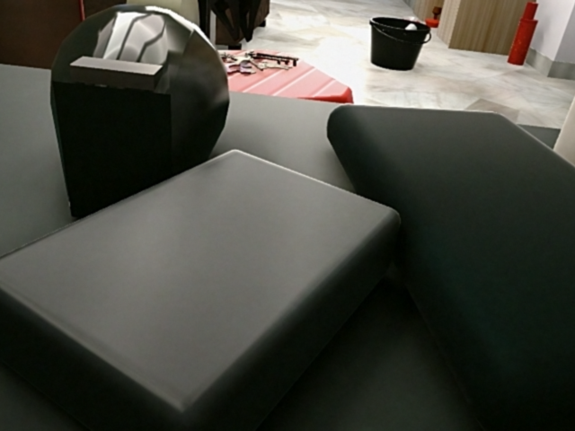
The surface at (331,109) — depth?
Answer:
294 millimeters
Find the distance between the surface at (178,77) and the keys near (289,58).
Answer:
751 millimeters
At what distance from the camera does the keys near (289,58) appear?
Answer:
872 millimeters
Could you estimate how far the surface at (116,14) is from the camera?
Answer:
181 millimeters
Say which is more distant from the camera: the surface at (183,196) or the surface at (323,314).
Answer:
the surface at (183,196)
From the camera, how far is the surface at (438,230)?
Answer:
143 millimeters
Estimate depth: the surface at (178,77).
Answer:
157 millimeters
